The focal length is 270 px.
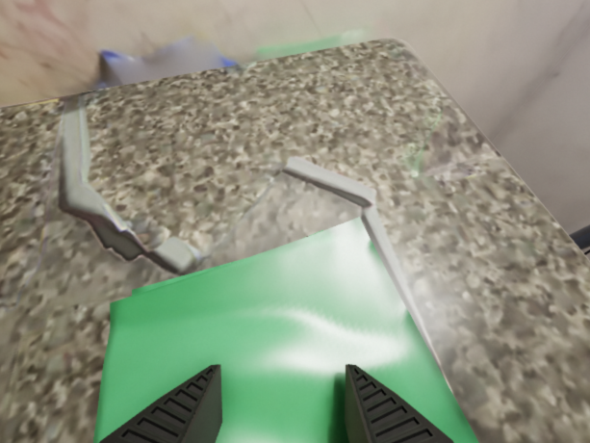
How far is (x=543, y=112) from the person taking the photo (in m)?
0.47

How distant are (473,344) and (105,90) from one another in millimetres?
385

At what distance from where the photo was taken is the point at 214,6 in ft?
0.82

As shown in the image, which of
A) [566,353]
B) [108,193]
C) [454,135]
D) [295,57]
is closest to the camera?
[566,353]

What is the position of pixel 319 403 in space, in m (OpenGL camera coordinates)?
(0.011, -0.084, -0.126)

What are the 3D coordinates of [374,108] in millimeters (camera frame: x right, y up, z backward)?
(77, 109, -262)

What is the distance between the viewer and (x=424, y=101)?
0.27 meters

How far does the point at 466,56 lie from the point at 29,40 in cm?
48.6

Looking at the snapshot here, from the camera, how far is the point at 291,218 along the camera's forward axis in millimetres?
207

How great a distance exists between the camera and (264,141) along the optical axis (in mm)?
245

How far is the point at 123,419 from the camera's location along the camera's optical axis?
0.393 ft

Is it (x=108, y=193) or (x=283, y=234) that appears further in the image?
(x=108, y=193)

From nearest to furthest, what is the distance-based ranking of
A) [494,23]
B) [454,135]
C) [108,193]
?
[108,193] → [454,135] → [494,23]

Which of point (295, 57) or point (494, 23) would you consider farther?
point (494, 23)

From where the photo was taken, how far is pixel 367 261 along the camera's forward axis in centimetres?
15.4

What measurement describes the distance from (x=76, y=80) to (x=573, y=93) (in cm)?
66.4

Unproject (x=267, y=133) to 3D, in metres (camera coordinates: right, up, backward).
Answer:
(-0.025, 0.080, -0.250)

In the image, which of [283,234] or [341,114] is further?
[341,114]

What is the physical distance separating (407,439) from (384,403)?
0.048ft

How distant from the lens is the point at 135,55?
0.27 m

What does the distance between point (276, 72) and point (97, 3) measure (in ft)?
0.52

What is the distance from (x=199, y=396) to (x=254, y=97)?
25.4 centimetres

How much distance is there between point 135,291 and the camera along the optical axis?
6.30 inches
